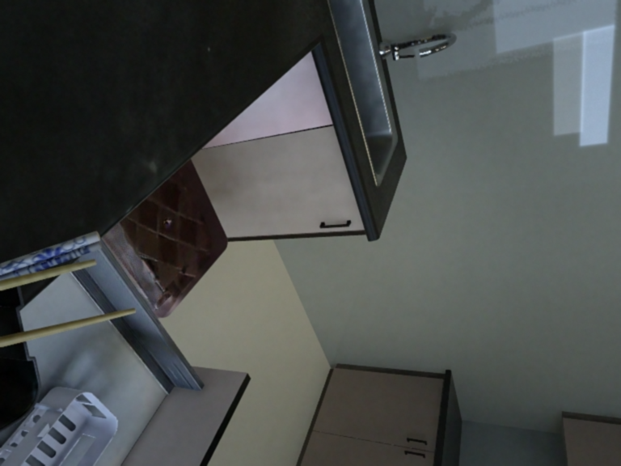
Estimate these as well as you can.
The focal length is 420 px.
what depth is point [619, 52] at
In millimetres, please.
1350 millimetres.
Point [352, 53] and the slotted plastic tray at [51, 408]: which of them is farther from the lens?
Point [352, 53].
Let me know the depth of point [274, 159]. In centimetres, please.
137.9 centimetres.
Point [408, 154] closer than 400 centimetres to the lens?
Yes.
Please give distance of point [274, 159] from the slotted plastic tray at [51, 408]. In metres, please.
0.970 metres.
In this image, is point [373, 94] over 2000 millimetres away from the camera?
No.
